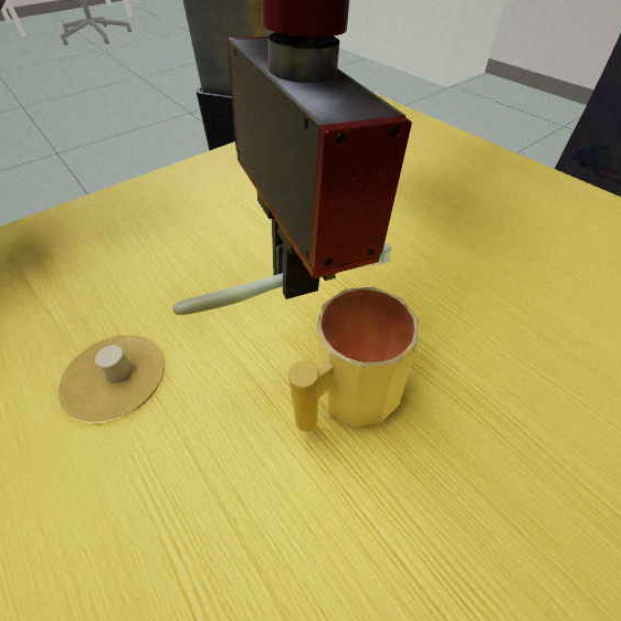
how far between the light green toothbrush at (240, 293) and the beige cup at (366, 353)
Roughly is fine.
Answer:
0.16m
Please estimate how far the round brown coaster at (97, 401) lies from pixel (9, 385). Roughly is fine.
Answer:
0.10m
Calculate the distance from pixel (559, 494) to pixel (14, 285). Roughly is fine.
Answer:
0.61m
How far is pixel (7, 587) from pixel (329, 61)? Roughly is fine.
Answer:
0.41m
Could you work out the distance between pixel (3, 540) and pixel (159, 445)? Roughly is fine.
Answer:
0.12m
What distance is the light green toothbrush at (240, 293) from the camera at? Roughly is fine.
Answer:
0.31m
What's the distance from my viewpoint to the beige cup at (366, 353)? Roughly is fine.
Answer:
0.40m
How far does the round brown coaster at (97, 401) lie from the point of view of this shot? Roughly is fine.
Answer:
0.39m
